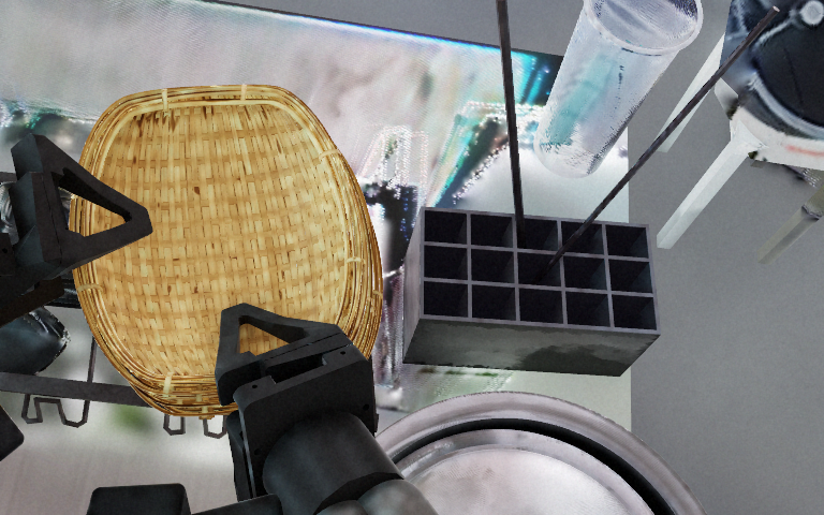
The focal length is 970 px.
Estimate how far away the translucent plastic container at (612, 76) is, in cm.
78.4
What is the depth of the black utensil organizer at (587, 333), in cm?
73.4
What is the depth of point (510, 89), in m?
0.638
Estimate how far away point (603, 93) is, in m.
0.758
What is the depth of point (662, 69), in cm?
73.7
